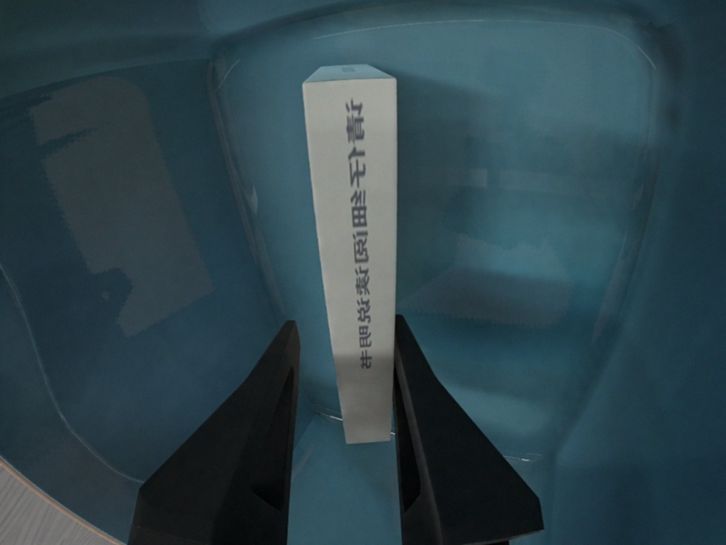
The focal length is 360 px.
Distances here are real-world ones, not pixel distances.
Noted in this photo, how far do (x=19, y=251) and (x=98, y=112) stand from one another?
0.183 ft

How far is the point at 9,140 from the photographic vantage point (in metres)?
0.068

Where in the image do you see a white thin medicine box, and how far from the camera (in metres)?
(361, 222), 0.075 metres

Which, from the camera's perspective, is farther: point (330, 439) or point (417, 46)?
point (330, 439)

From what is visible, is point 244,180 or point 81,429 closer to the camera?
point 81,429

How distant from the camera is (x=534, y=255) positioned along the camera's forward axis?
0.434 feet

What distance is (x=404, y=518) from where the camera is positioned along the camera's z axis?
89 mm

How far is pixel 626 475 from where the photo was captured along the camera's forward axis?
0.290 feet

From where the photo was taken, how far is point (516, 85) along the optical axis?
101 millimetres

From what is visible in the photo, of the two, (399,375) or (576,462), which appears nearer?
(399,375)

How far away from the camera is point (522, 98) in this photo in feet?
0.336

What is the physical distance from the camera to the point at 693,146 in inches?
2.66

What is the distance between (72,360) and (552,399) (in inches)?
8.89

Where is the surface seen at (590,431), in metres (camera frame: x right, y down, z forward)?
(0.109, 0.076, 0.138)

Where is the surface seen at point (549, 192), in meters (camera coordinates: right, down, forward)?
(0.068, -0.029, 0.116)

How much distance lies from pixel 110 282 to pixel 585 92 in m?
0.182

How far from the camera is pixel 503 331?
159 millimetres

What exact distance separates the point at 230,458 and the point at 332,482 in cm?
19.2
